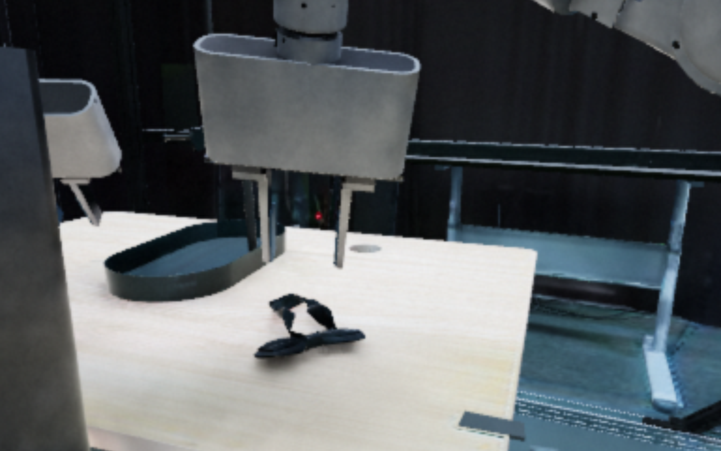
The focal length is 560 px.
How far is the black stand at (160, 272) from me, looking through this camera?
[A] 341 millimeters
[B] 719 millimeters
[B]
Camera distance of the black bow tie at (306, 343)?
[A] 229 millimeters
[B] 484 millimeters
[B]
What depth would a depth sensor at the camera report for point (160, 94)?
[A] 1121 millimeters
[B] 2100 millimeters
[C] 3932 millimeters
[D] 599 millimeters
[B]
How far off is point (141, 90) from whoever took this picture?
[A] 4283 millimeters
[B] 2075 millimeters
[B]
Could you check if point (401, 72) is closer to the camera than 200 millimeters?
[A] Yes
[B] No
[B]
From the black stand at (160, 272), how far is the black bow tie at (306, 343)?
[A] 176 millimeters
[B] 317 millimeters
[B]
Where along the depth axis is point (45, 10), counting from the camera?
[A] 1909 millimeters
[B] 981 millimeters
[A]
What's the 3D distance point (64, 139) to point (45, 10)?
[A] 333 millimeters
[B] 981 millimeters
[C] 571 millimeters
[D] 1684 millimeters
[D]
